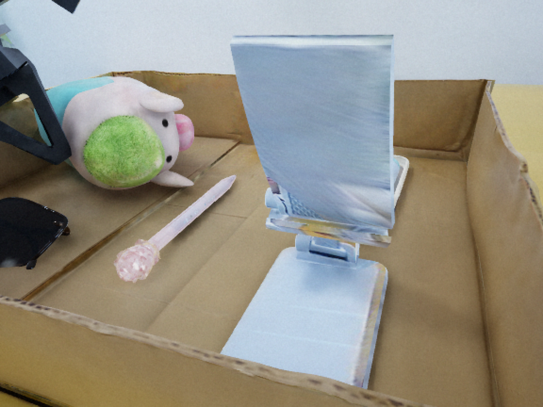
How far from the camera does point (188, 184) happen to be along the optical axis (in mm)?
343

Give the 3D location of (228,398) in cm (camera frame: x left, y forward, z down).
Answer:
(1.2, 10.4, 5.5)

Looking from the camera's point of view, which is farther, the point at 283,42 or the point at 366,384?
the point at 366,384

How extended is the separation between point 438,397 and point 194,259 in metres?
0.17

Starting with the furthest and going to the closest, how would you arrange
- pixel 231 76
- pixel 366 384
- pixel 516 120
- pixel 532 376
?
pixel 516 120
pixel 231 76
pixel 366 384
pixel 532 376

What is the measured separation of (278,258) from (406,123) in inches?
9.07

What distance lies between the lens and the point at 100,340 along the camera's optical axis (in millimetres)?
109

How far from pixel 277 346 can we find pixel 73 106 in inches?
10.91

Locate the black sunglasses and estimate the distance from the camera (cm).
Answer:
(29, 232), 26.8 cm

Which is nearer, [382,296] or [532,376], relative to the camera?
[532,376]

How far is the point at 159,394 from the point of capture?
120 mm

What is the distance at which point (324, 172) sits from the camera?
174 mm

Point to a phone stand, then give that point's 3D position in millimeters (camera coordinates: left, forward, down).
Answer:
[298, 105], at (-11, 153, -41)

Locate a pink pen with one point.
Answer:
(145, 254)

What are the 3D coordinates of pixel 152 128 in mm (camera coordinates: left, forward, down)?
(102, 318, -64)

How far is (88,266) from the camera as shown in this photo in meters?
0.26

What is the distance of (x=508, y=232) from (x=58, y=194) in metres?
0.37

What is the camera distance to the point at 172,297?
0.23 m

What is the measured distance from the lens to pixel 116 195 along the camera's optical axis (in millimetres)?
349

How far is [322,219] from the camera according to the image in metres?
0.20
